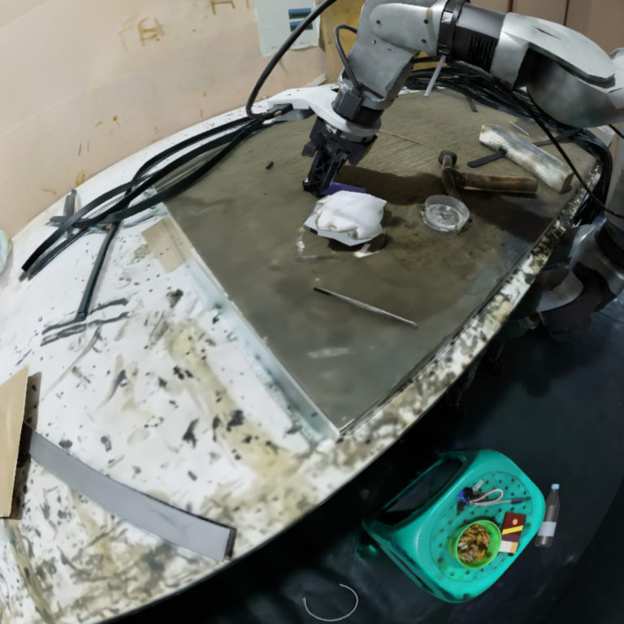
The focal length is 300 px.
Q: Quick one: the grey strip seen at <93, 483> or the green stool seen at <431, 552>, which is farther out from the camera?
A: The green stool
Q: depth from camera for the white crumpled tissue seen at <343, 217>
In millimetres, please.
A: Roughly 281 millimeters
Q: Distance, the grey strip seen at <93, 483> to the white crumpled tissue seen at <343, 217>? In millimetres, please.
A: Roughly 344 millimeters
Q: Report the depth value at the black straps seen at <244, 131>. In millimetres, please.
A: Roughly 484 millimeters
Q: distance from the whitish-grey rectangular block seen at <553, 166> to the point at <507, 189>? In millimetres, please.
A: Roughly 134 millimeters
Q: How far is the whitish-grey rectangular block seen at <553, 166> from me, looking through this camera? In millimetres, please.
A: Roughly 343 millimeters
